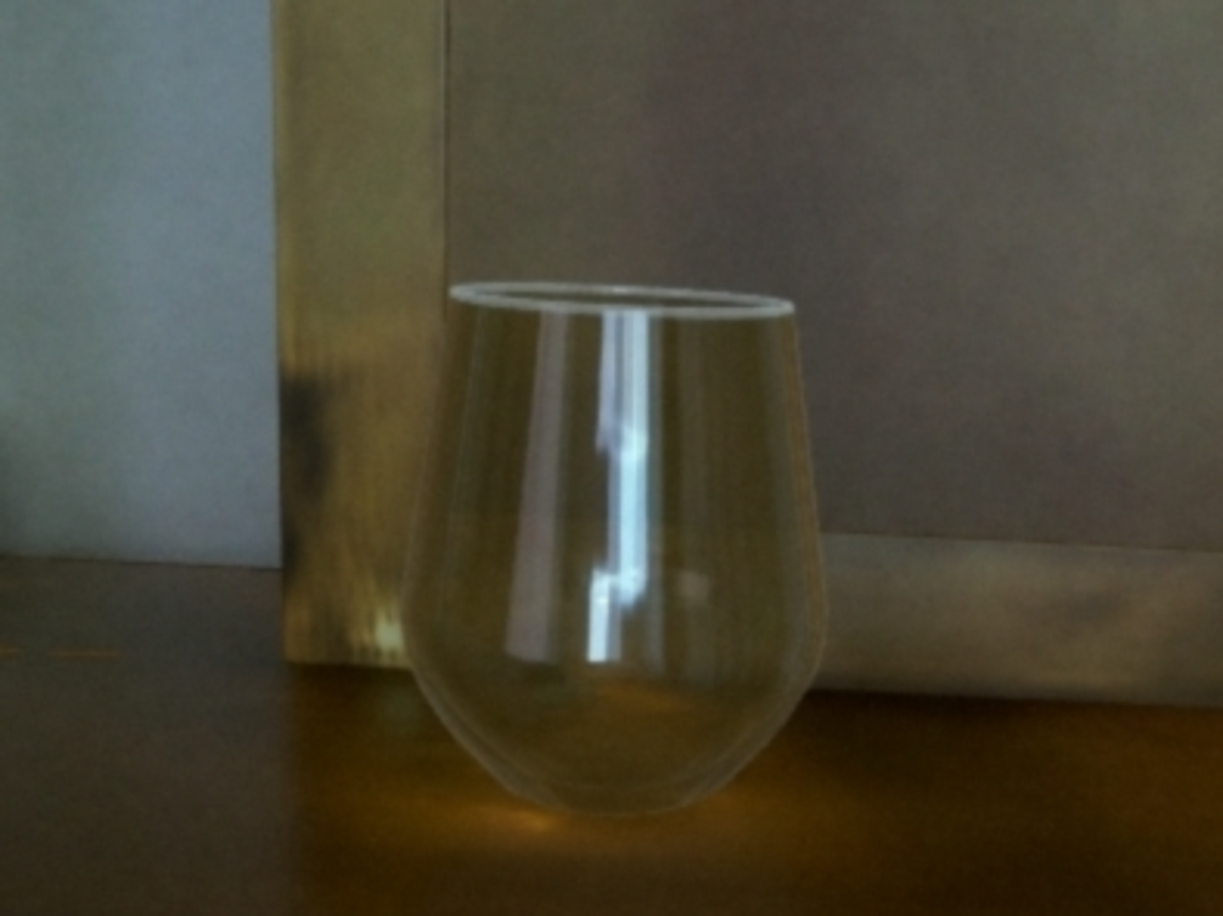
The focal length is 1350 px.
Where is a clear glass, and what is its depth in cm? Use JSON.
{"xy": [582, 641], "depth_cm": 25.4}
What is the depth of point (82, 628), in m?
0.392
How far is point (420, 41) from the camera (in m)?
0.340
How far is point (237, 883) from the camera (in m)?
0.252
